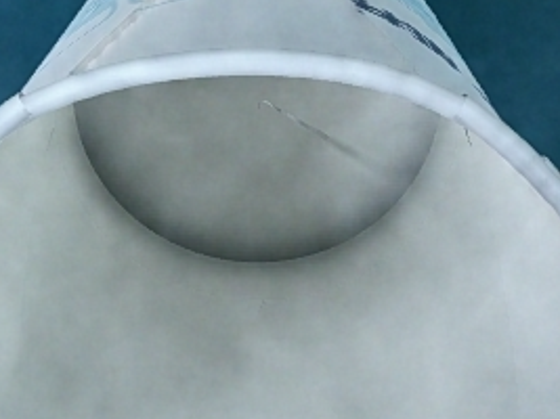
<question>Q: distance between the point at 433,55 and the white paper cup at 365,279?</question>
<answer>Approximately 63 millimeters.</answer>
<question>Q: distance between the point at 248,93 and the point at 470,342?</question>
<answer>Approximately 52 millimeters.</answer>
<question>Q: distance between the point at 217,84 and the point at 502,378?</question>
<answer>Approximately 64 millimeters.</answer>
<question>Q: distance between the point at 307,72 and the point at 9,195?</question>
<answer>Approximately 60 millimeters.</answer>
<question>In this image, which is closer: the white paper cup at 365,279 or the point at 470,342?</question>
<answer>The point at 470,342.</answer>
